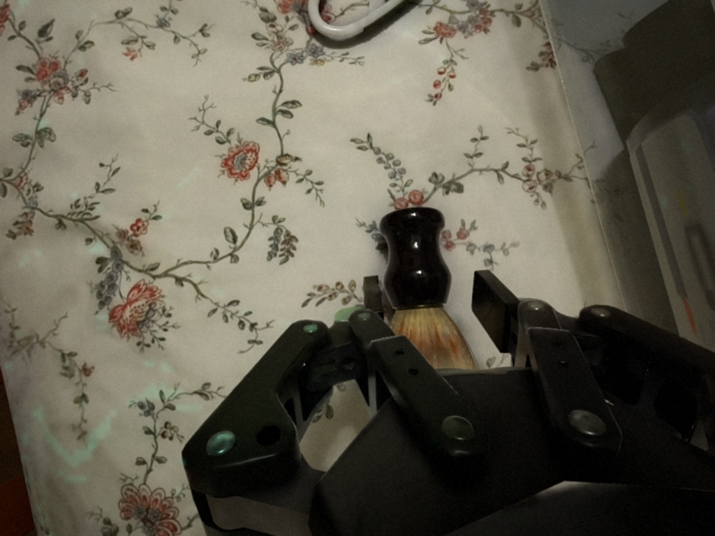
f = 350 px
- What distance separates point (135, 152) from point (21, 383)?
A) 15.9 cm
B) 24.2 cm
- A
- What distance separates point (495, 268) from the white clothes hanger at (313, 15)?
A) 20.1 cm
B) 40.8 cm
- A
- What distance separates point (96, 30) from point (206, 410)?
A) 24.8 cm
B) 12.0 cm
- A
